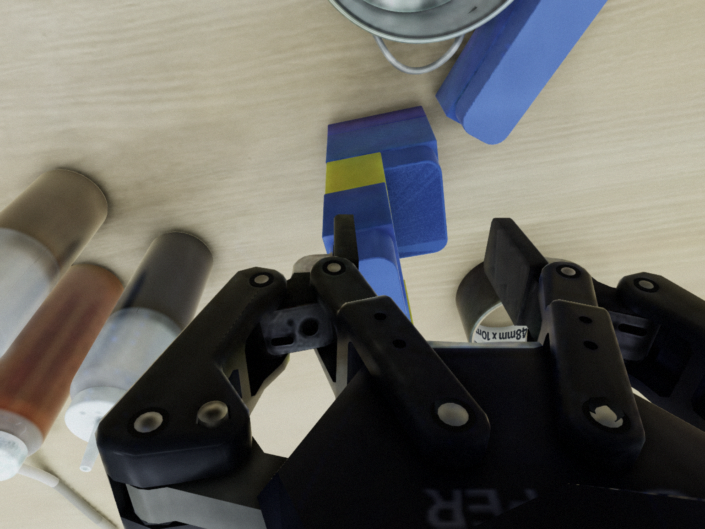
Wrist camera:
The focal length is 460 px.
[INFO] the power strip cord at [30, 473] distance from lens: 20 inches
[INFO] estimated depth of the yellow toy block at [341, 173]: 10 inches
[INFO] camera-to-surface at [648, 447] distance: 3 inches
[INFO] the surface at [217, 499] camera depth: 3 inches
